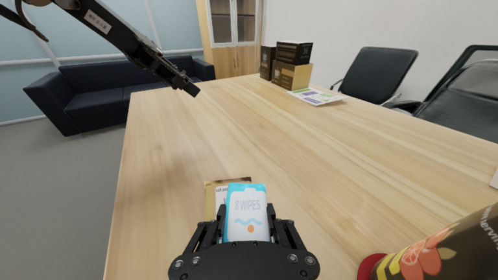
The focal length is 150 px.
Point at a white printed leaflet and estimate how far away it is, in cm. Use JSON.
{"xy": [312, 97], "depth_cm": 58.5}
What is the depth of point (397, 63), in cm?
111.1
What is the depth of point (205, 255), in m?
0.098
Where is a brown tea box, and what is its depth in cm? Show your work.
Position in the image: (284, 79)
Edge pixels: (271, 75), (310, 77)
Size in pixels = √((310 − 271)² + (77 − 75)²) = 39 px
Actual size ≈ 17.5 cm
Depth = focal length × actual size / size in pixels = 150 × 17.5 / 39 = 67.3 cm
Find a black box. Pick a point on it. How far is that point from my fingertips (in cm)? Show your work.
Where the fingertips would meet: at (246, 211), depth ≈ 16.3 cm
Black box: at (299, 54), depth ≈ 57.1 cm
Ahead = object depth − fingertip depth = 57.1 − 16.3 = 40.8 cm
Right of the fingertips ≈ 19.1 cm
Down from the fingertips ≈ -39.9 cm
Total distance = √(ahead² + right² + down²) = √(40.8² + 19.1² + (-39.9)²) = 60.2 cm
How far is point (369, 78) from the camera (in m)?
1.250
